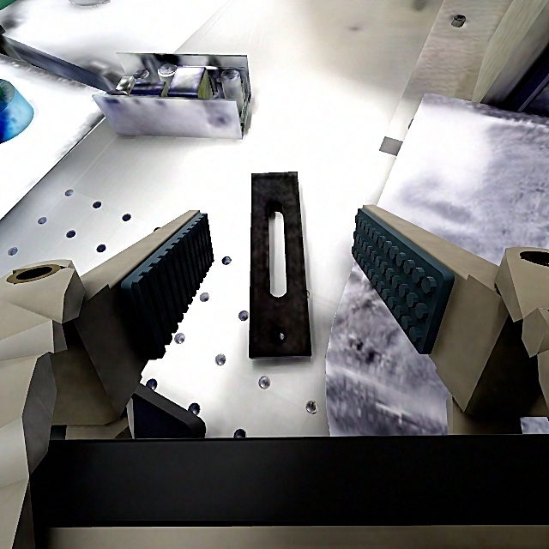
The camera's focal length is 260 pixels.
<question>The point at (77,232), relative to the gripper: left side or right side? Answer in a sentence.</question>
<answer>That's left.</answer>
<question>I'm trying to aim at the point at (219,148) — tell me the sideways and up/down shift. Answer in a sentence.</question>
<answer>Shift 4.5 centimetres to the left and 2.8 centimetres up.</answer>
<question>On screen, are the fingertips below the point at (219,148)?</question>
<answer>Yes.</answer>
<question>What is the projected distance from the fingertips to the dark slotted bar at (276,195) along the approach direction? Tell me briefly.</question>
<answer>Looks like 6.7 centimetres.</answer>
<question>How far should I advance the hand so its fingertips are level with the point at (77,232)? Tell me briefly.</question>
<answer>Approx. 6.2 centimetres.</answer>
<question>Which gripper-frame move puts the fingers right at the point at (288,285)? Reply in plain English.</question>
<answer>About 0.5 centimetres to the right, 3.6 centimetres down and 2.1 centimetres forward.</answer>
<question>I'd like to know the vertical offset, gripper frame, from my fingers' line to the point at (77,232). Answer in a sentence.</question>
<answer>I'd say 2.0 centimetres down.</answer>
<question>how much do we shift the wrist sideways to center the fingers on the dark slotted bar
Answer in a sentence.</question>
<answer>I'd say 0.2 centimetres to the left.</answer>
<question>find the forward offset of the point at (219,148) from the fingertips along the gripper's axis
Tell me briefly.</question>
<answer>Still 11.5 centimetres.</answer>
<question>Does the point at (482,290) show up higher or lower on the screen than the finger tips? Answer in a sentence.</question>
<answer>In the photo, the point at (482,290) appears lower than the finger tips.</answer>
